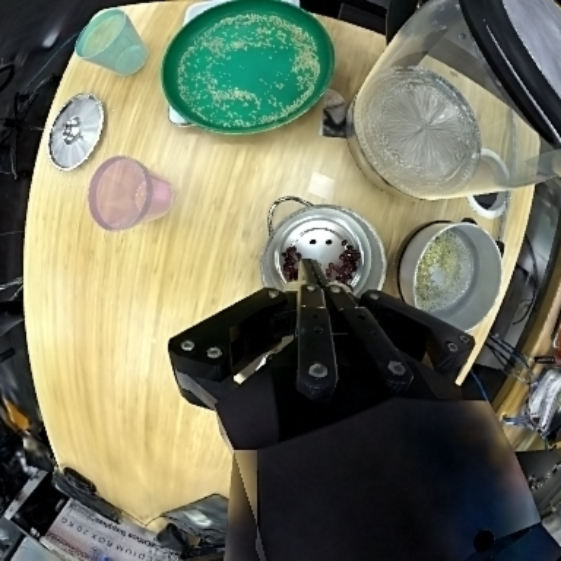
Need the left-right offset of the green plate located at (311, 27) wrt the fingertips. (in millimeters) Tell me briefly.
Answer: Close to 25 mm to the right.
wrist view, fingers at the green plate located at (311, 27), up or down? Tell me briefly.
Answer: It's up.
Depth estimate for the green plate located at (311, 27), please. (in millimeters) Tell me briefly.
Answer: 208 mm.
Verify: TCP axis passes within 40 mm of the surface at (330, 165).
Answer: Nope
You're trying to reach the gray container located at (475, 289). Move left or right? Tell me briefly.
Answer: Going by the photo, right.
